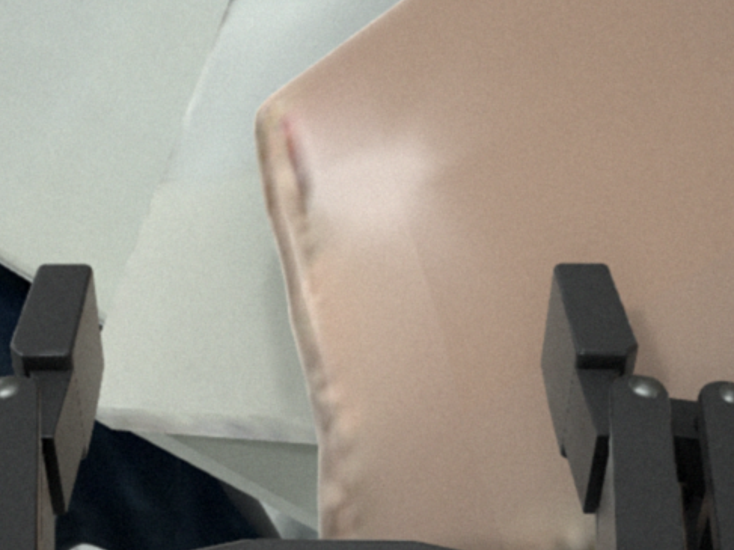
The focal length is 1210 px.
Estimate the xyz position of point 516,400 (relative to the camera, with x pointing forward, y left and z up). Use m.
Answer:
(0.207, -0.025, -0.021)

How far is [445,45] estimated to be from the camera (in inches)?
10.70

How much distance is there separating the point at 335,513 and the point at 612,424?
0.292ft

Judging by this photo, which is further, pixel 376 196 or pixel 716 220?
pixel 376 196

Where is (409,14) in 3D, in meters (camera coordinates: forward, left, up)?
(0.289, -0.010, 0.062)

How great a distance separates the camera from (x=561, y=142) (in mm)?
232

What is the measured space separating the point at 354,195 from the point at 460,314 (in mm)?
50

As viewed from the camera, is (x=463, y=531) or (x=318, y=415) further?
(x=318, y=415)

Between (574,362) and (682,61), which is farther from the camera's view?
(682,61)

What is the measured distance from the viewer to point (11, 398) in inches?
5.61

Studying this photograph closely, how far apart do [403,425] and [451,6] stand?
0.353 feet

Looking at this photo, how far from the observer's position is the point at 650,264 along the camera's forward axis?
0.204 m

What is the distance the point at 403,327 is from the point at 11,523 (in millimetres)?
116

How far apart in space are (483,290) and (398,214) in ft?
0.110

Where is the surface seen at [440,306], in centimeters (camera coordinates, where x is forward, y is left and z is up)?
(22.9, -1.4, -0.6)

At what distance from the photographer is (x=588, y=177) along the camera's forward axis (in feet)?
0.731

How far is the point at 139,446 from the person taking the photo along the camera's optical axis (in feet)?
3.273

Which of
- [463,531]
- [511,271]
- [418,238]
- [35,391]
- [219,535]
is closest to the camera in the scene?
[35,391]

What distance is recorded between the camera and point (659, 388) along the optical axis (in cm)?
14.7

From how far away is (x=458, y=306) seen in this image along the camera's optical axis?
226mm

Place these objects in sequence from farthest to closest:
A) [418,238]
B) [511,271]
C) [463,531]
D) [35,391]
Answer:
[418,238] > [511,271] > [463,531] > [35,391]

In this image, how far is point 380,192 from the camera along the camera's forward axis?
258 millimetres

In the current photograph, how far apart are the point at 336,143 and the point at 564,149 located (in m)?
0.065
